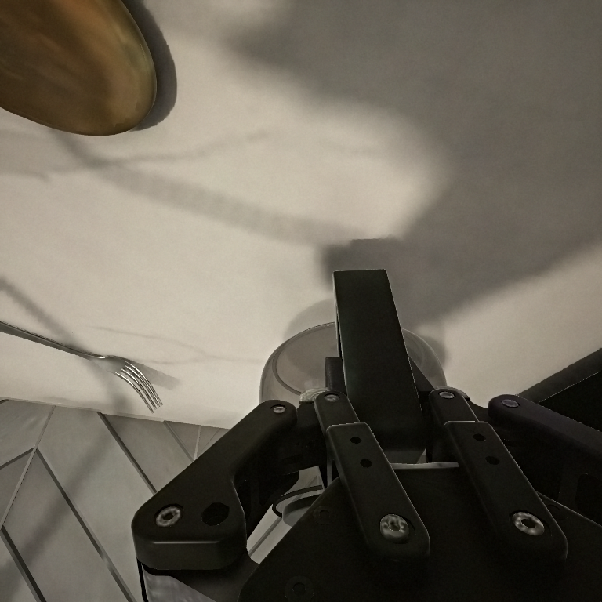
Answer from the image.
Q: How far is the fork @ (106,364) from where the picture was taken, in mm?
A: 306 mm
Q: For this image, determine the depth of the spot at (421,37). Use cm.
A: 14.0 cm
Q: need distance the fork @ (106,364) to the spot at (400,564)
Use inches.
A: 12.0 in
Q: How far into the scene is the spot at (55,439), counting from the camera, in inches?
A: 13.7 in
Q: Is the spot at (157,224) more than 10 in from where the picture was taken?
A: no
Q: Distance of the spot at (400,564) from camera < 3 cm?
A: no
